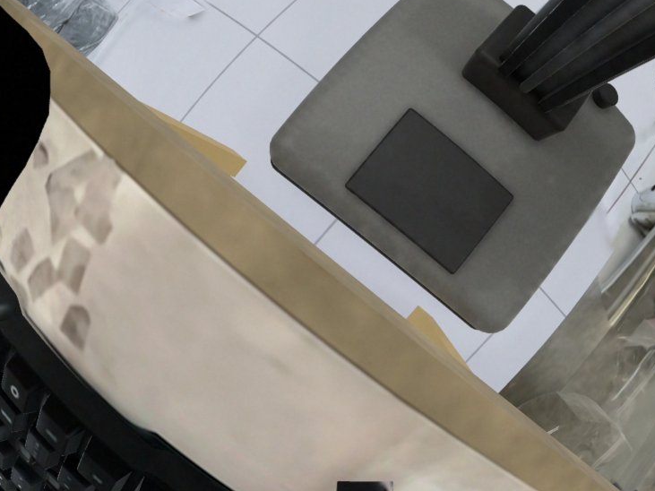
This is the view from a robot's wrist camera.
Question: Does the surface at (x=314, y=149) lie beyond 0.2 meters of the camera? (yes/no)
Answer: yes

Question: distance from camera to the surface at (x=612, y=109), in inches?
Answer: around 18.2 inches

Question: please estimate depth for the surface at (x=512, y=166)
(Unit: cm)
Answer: around 48.7 centimeters

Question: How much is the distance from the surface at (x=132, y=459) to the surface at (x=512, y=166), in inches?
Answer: around 21.5 inches

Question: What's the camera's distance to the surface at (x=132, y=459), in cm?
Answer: around 10.8 centimeters

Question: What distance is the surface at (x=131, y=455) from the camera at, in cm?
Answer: around 11.0 centimeters

